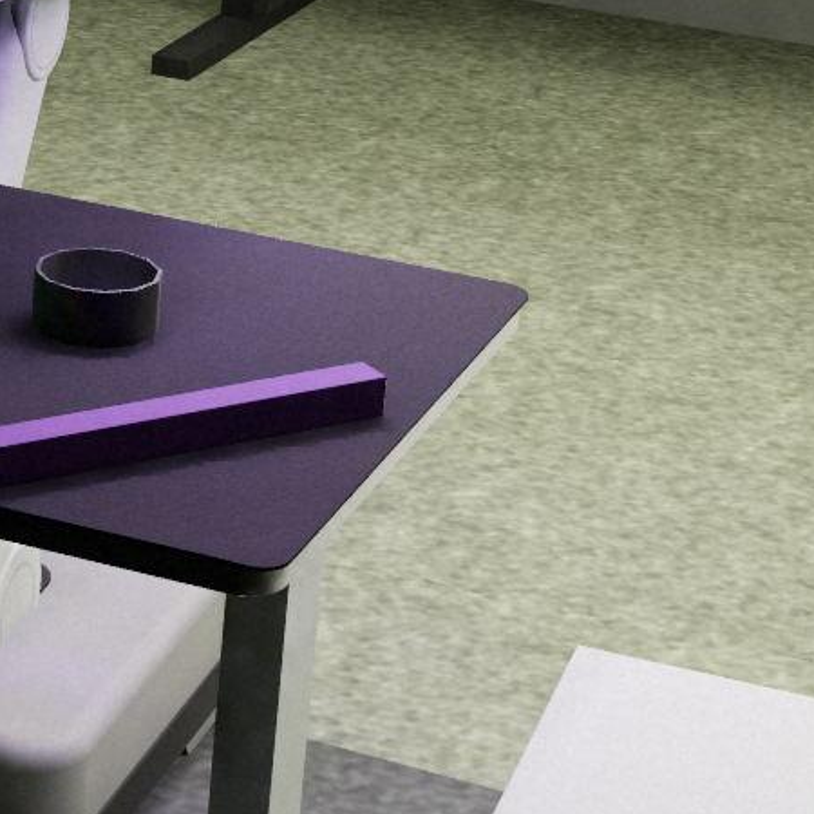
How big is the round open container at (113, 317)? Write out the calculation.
Real span ≈ 9.7 cm
Edges: (32, 293), (158, 302)
Span in pixels = √((158 - 32)² + (302 - 293)²) = 126 px
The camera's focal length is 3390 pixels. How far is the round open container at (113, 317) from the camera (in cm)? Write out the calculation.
Distance = focal length × real span / span in pixels = 3390 × 9.7 / 126 = 261.0 cm
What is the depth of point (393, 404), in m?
2.514
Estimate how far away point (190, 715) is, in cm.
347.1
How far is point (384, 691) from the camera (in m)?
3.702
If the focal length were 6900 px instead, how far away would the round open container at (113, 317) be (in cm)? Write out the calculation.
Distance = focal length × real span / span in pixels = 6900 × 9.7 / 126 = 531.2 cm
